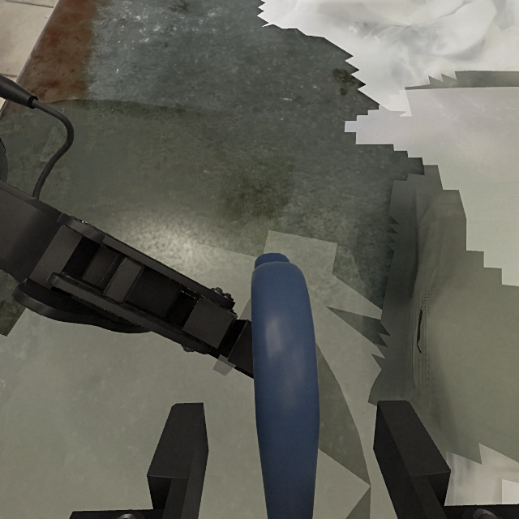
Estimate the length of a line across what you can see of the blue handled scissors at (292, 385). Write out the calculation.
Actual size ≈ 1.3 cm
Endpoints: (253, 387), (318, 384)
Size in the image = √((318 − 253)² + (387 − 384)²) = 65 px
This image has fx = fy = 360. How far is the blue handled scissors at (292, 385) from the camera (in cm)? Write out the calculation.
Distance from the camera = focal length × actual size ÷ size in the image = 360 × 1.3 ÷ 65 = 7.2 cm
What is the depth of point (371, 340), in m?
0.31
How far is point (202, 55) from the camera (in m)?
0.41
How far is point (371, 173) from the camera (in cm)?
36.4
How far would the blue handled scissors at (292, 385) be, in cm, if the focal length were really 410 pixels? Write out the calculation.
Distance from the camera = focal length × actual size ÷ size in the image = 410 × 1.3 ÷ 65 = 8.2 cm
